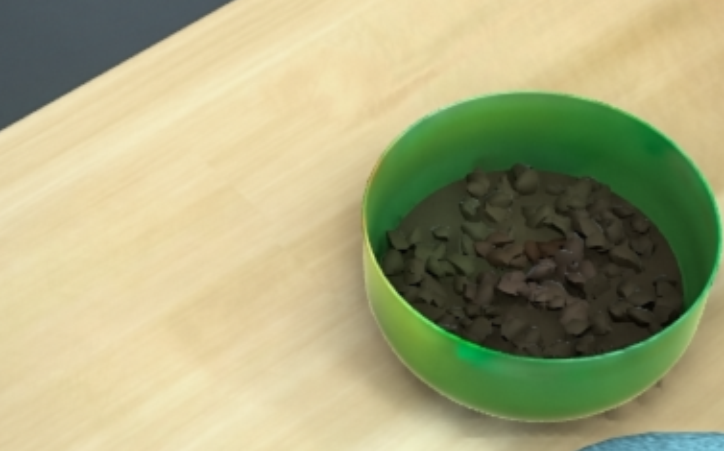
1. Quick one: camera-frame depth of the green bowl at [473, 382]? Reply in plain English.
The camera sees the green bowl at [473, 382] at a depth of 75.9cm.
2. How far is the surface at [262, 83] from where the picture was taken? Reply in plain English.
The depth of the surface at [262, 83] is 88.1cm.
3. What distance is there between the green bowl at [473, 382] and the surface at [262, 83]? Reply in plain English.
The real-world distance between the green bowl at [473, 382] and the surface at [262, 83] is approximately 17.5cm.
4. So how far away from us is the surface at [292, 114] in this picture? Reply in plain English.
The camera sees the surface at [292, 114] at a depth of 87.1cm.
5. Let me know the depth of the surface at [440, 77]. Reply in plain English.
From where the picture was taken, the surface at [440, 77] is about 88.6cm away.
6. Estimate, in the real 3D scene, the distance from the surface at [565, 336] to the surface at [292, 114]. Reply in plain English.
In the real scene, the surface at [565, 336] and the surface at [292, 114] are separated by 14.7cm, point to point.
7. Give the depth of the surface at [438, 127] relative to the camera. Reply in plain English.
Along the camera's viewing axis, the surface at [438, 127] is 81.6cm out.
